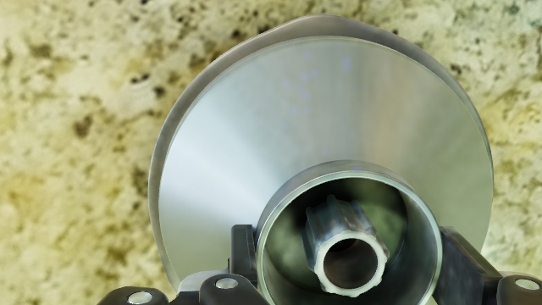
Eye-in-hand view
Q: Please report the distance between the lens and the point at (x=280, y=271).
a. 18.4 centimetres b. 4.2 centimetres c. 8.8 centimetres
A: a.
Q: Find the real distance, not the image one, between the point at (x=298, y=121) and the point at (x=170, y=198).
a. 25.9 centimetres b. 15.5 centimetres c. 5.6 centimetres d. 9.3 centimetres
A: c.
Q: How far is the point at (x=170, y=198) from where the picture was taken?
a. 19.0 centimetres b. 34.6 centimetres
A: a.
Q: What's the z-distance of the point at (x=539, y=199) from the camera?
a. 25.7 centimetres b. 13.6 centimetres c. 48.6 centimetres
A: a.
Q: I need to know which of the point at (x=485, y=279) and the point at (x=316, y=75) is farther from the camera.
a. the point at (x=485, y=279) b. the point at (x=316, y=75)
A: b.
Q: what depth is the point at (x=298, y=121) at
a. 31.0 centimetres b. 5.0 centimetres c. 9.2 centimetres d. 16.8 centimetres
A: d.
